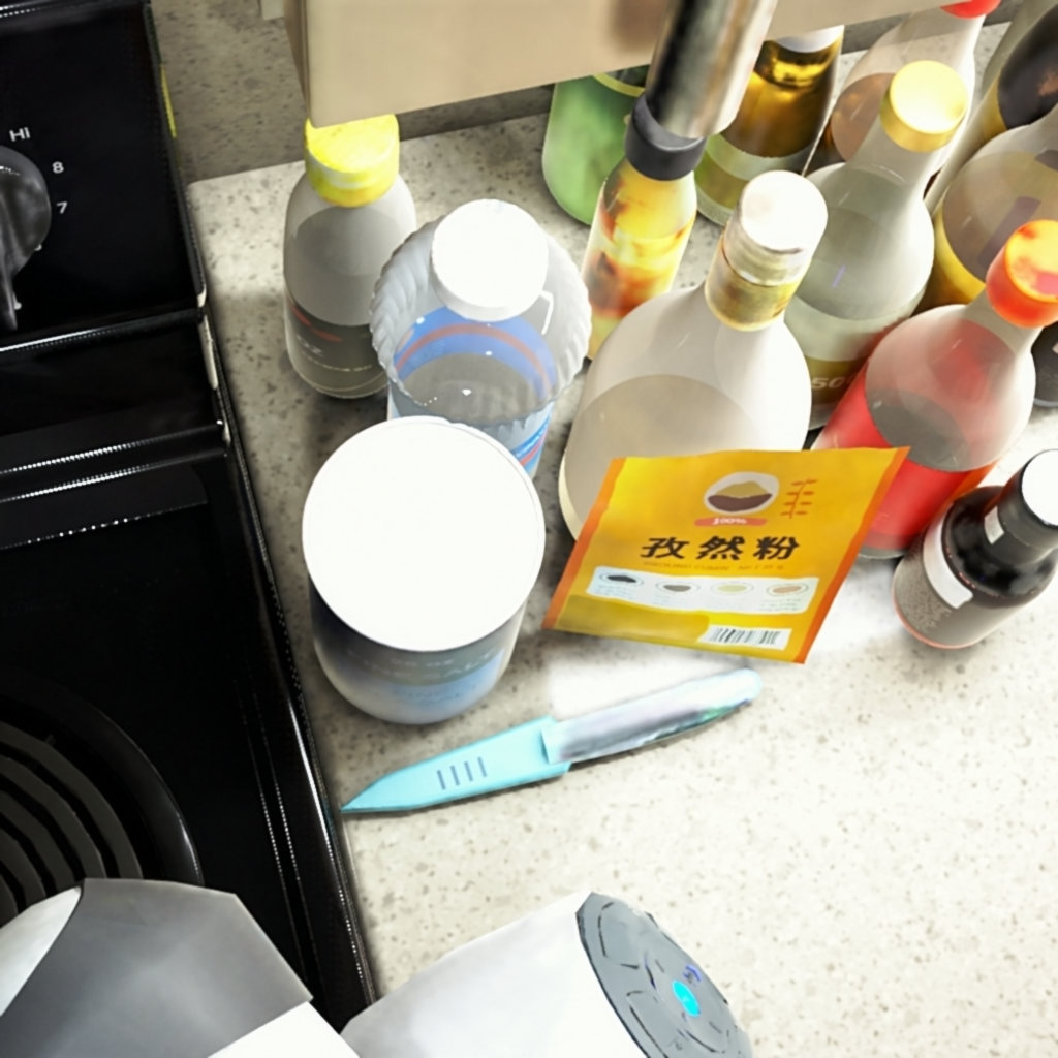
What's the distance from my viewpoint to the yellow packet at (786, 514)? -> 78.6 cm
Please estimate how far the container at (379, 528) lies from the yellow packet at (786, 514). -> 15.9 cm
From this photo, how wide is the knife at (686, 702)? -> 2.5 cm
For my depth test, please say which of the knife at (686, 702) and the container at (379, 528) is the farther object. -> the knife
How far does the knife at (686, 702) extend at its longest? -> 17.3 cm
